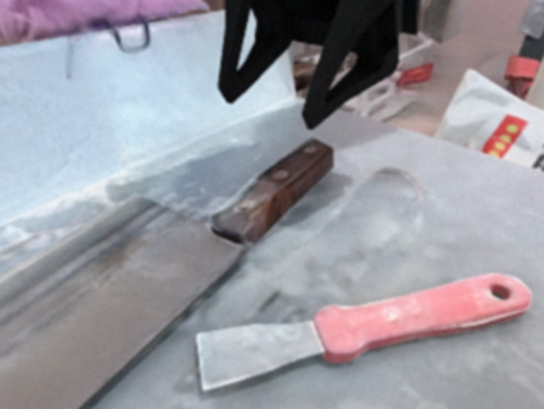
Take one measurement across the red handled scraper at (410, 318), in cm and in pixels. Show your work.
Physical size ~ 17.1 cm
Edges: (199, 361), (531, 294)
Size in pixels = sqrt((531 - 199)**2 + (361 - 294)**2) = 339 px
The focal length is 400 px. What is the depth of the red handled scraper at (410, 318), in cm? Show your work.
Distance from the camera = focal length * physical size / size in pixels = 400 * 17.1 / 339 = 20.2 cm
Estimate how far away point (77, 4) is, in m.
0.238
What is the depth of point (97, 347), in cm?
17.1
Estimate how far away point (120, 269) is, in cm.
20.6
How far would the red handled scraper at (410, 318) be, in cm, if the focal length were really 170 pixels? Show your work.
Distance from the camera = focal length * physical size / size in pixels = 170 * 17.1 / 339 = 8.6 cm
